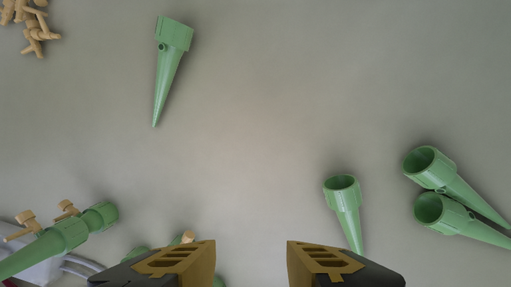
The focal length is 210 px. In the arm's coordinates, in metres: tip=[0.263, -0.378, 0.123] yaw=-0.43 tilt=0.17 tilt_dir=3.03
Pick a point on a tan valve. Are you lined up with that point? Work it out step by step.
Tan valve: at (36, 46)
Spot straight below the gripper: (267, 193)
Error right in the image ~ -0.248 m
Error up in the image ~ 0.152 m
Image right, in the arm's axes = (cos(yaw), sin(yaw)) = (cos(-0.43), sin(-0.43)) = (0.909, -0.417)
Image up, in the arm's axes = (-sin(yaw), cos(yaw)) = (0.417, 0.909)
Move = error right * image right + error up * image up = -0.248 * (0.909, -0.417) + 0.152 * (0.417, 0.909) = (-0.162, 0.242) m
Target = tip + move = (0.263, -0.378) + (-0.162, 0.242) = (0.101, -0.136) m
Length of the move = sqrt((-0.162)**2 + 0.242**2) = 0.291 m
Lined up (within 0.02 m)? 0.291 >= 0.02, so no
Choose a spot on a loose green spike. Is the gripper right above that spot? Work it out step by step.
Loose green spike: at (438, 165)
Spot straight below the gripper: (267, 193)
Error right in the image ~ 0.132 m
Error up in the image ~ 0.042 m
Image right, in the arm's axes = (cos(yaw), sin(yaw)) = (cos(-0.43), sin(-0.43)) = (0.909, -0.417)
Image up, in the arm's axes = (-sin(yaw), cos(yaw)) = (0.417, 0.909)
Move = error right * image right + error up * image up = 0.132 * (0.909, -0.417) + 0.042 * (0.417, 0.909) = (0.138, -0.017) m
Target = tip + move = (0.263, -0.378) + (0.138, -0.017) = (0.401, -0.395) m
Length of the move = sqrt(0.138**2 + (-0.017)**2) = 0.139 m
Lined up (within 0.02 m)? 0.139 >= 0.02, so no
